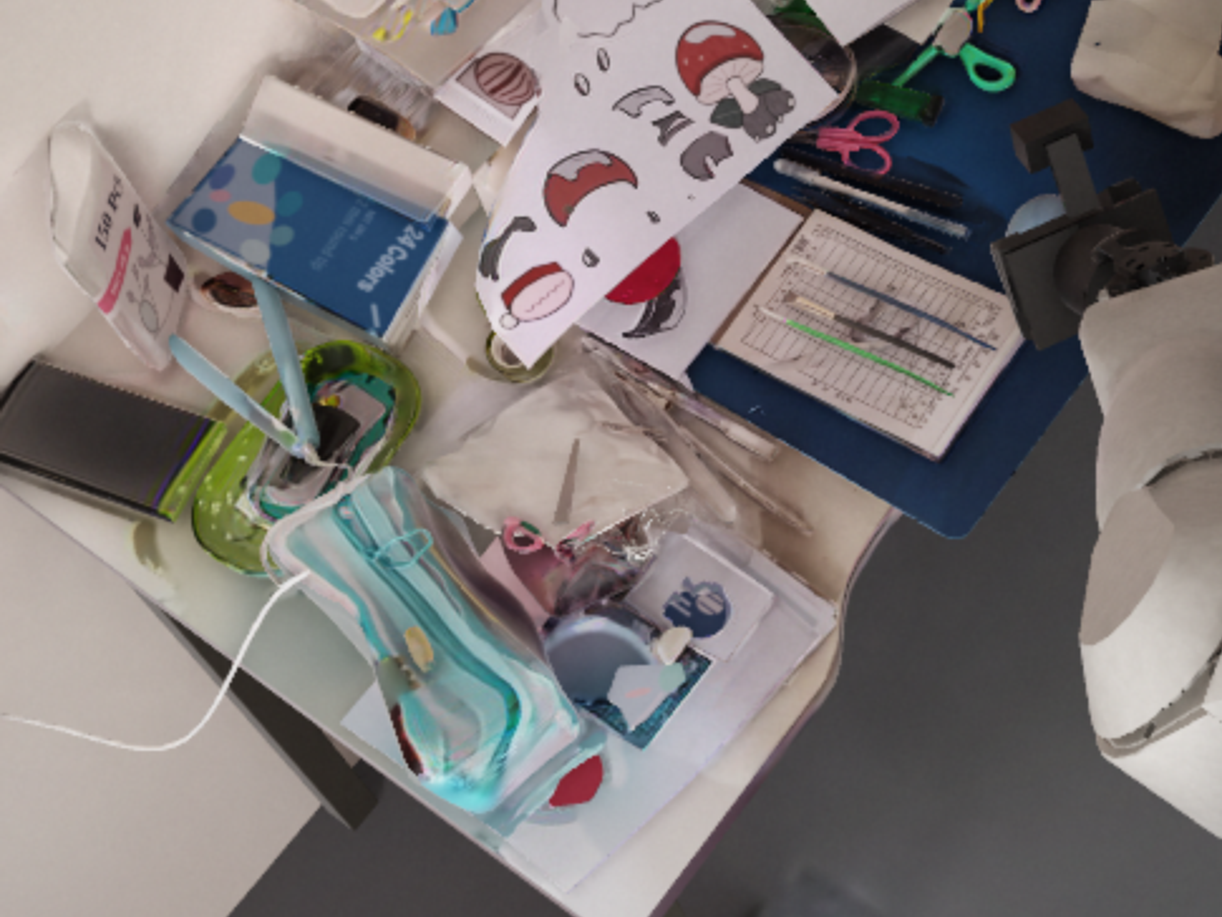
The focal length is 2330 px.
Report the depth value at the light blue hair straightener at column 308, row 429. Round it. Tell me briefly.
I'd estimate 1.5 m.

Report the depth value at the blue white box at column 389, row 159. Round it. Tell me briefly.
I'd estimate 1.6 m.

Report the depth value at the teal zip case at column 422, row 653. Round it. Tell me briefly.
I'd estimate 1.3 m.

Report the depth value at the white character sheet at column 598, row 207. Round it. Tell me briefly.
I'd estimate 1.5 m.

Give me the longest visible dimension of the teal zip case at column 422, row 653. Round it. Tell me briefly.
Around 0.2 m long.

